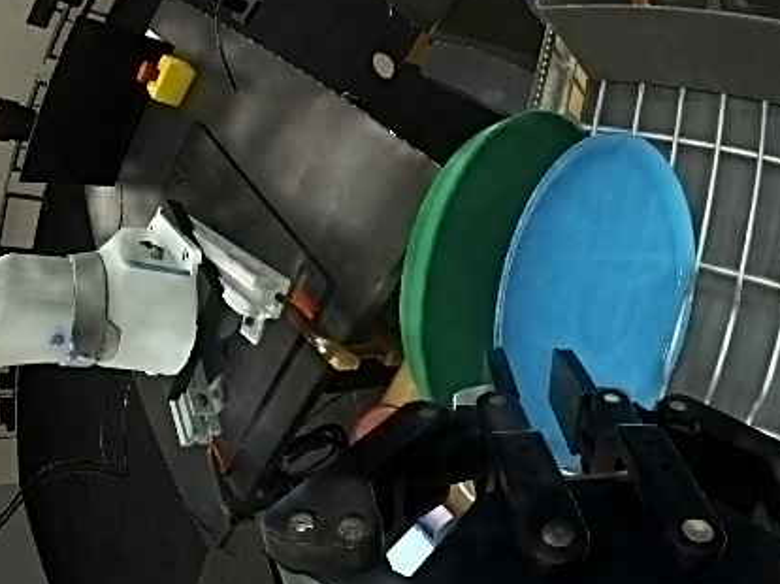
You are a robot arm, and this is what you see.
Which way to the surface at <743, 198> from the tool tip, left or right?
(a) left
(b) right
(b) right
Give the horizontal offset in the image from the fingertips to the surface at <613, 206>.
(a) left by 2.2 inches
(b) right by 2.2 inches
(b) right by 2.2 inches
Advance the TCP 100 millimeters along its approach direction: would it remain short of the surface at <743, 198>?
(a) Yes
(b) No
(a) Yes
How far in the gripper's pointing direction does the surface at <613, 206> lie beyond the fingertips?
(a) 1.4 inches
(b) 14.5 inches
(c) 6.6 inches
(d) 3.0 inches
(d) 3.0 inches
